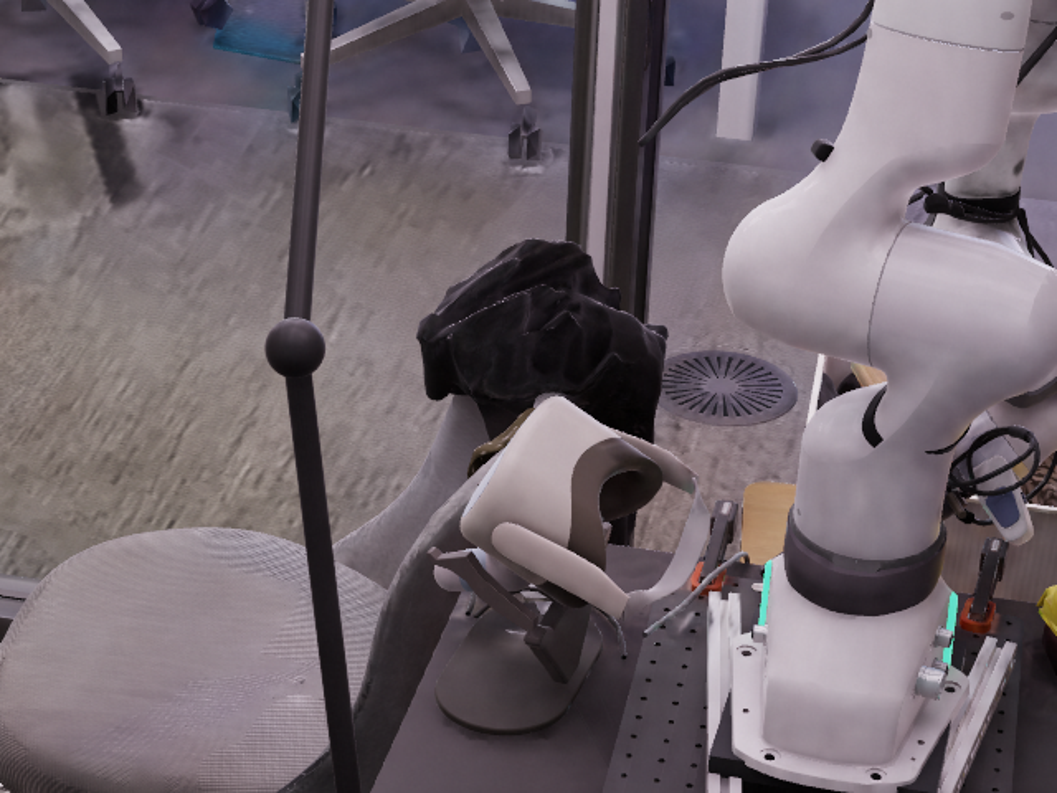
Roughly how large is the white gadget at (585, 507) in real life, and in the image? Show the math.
Actual size ~ 17.8 cm
Edges: (502, 452), (688, 576)
Size in pixels = sqrt((688 - 502)**2 + (576 - 452)**2) = 224 px
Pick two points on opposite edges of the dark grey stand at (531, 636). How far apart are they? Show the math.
Actual size ~ 11.4 cm
Edges: (462, 641), (601, 633)
Size in pixels = sqrt((601 - 462)**2 + (641 - 633)**2) = 139 px
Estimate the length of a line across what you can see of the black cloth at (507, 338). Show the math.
Actual size ~ 24.0 cm
Edges: (416, 337), (665, 342)
Size in pixels = sqrt((665 - 416)**2 + (342 - 337)**2) = 249 px
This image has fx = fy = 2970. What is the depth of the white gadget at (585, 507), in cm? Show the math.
Distance = focal length * actual size / size in pixels = 2970 * 17.8 / 224 = 236.0 cm
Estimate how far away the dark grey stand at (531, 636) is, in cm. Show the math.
Distance = focal length * actual size / size in pixels = 2970 * 11.4 / 139 = 243.6 cm
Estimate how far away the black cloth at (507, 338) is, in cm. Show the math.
Distance = focal length * actual size / size in pixels = 2970 * 24.0 / 249 = 286.3 cm
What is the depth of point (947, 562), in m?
2.664
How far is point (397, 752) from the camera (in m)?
2.280
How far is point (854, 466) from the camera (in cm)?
216.6
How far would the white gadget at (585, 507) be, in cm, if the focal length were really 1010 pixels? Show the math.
Distance = focal length * actual size / size in pixels = 1010 * 17.8 / 224 = 80.3 cm
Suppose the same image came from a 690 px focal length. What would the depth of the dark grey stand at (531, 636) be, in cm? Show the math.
Distance = focal length * actual size / size in pixels = 690 * 11.4 / 139 = 56.6 cm
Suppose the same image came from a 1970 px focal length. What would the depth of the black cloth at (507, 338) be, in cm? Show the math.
Distance = focal length * actual size / size in pixels = 1970 * 24.0 / 249 = 189.9 cm
